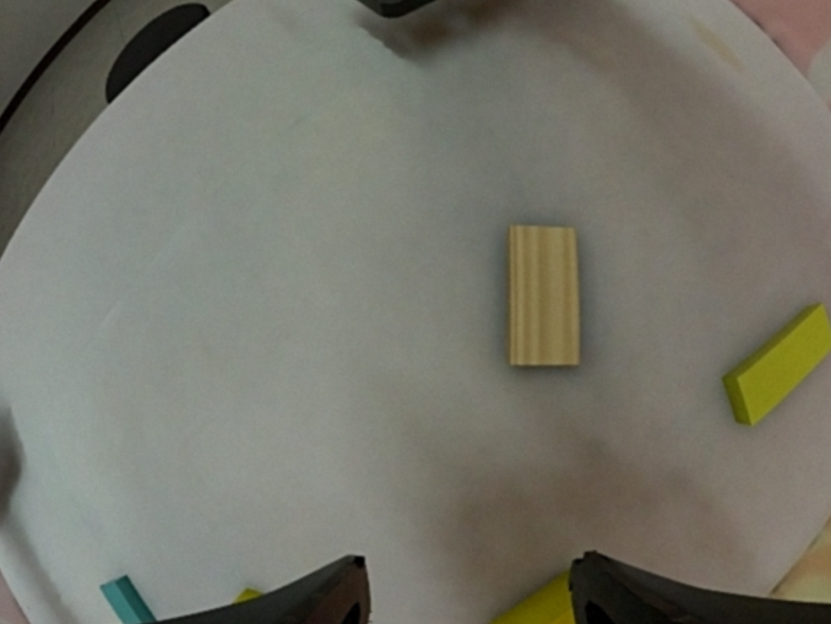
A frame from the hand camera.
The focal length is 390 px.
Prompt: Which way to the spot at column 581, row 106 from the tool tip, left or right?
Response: right

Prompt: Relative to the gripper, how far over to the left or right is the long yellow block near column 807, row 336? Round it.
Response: right by 19 cm

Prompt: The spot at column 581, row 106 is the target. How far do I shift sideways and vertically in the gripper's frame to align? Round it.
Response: right by 7 cm and up by 17 cm

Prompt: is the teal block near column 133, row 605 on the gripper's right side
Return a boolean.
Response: false

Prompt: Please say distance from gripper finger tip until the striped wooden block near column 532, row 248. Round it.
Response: approximately 13 cm

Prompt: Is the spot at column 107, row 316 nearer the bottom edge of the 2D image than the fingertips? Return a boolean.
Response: false

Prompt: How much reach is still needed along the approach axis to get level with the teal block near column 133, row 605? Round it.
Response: approximately 6 cm

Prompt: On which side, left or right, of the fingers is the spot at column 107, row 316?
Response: left

